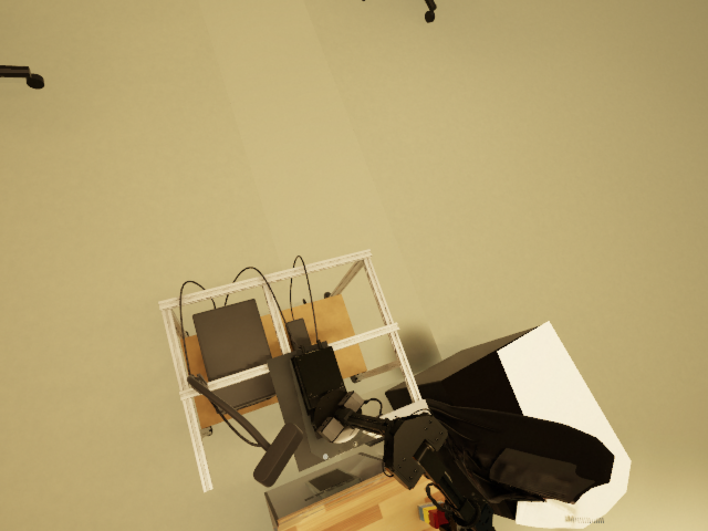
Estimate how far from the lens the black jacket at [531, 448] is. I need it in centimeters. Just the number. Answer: 113.7
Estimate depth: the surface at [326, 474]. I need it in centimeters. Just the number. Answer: 128.0
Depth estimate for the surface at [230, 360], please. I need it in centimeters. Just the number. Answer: 106.7
